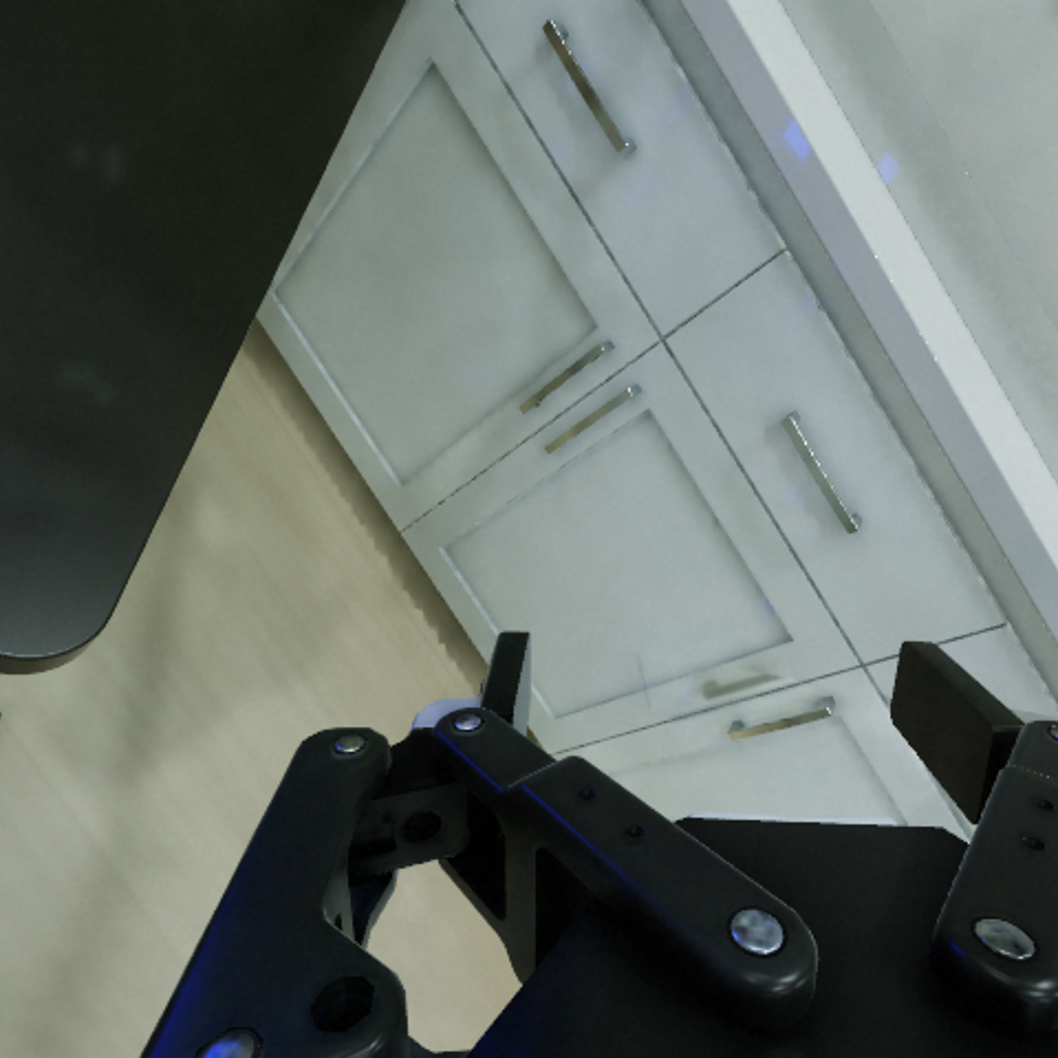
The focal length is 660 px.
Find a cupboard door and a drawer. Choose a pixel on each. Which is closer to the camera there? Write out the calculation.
Cupboard door: pixel (596, 519), depth: about 94.4 cm
Drawer: pixel (898, 587), depth: about 76.7 cm
Depths: 76.7 < 94.4
Closer: drawer
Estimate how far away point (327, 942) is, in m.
0.070
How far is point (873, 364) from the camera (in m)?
0.708
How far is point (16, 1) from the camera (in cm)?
28.7
